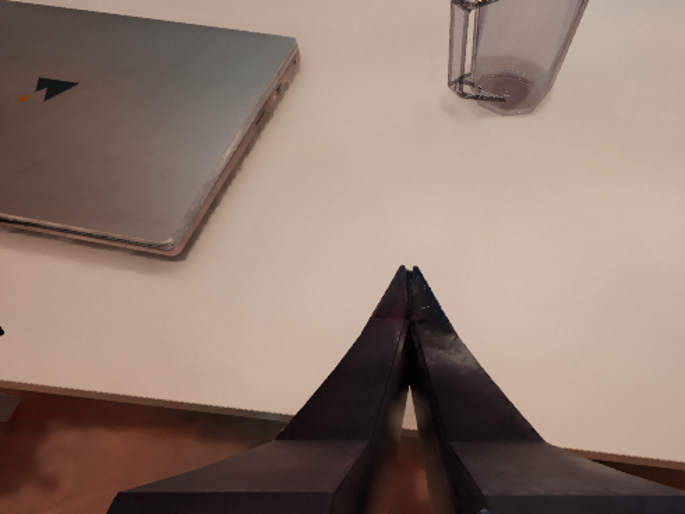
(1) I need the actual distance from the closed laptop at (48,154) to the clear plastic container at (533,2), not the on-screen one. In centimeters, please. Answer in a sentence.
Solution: They're about 33.8 centimeters apart.
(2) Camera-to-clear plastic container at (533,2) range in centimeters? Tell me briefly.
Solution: Around 22.9 centimeters.
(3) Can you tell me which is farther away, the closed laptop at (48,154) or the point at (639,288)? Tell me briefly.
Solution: Farther: the closed laptop at (48,154)
